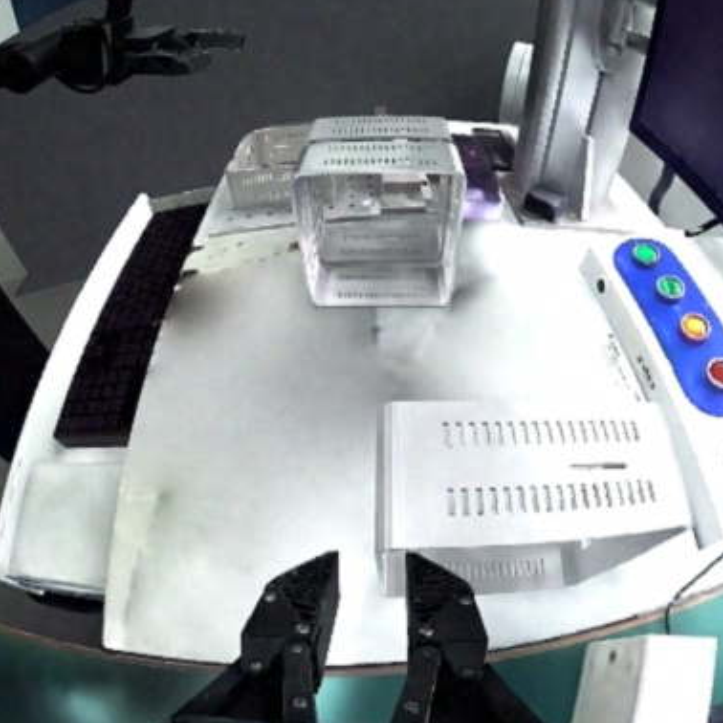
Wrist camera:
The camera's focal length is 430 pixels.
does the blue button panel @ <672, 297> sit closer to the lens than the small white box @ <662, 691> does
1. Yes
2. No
2. No

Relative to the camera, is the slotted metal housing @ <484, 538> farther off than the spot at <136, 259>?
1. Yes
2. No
2. No

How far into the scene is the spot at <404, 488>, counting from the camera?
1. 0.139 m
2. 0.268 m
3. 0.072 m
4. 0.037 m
1. 0.139 m

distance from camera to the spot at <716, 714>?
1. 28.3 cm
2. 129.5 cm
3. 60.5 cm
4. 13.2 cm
4. 13.2 cm

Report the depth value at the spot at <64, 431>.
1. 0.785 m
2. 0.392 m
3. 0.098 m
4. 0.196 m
2. 0.392 m

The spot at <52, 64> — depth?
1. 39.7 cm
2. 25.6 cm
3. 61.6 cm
1. 39.7 cm

